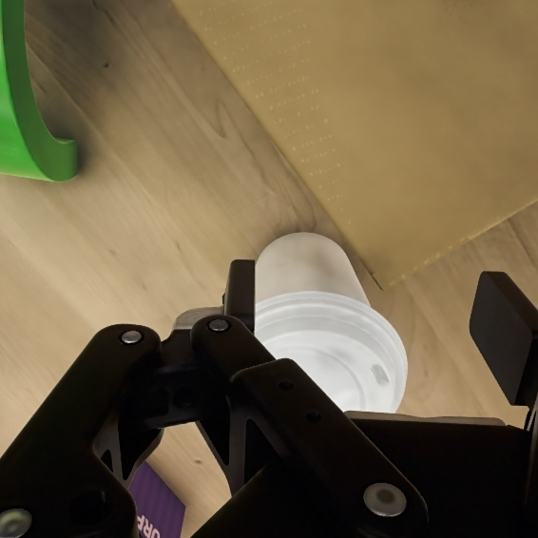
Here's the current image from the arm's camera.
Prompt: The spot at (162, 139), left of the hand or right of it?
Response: left

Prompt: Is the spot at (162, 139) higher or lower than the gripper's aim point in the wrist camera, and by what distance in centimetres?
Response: up by 2.1

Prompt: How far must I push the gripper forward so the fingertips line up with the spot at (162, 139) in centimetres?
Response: 12.0

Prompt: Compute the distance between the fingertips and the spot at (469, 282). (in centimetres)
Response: 15.8

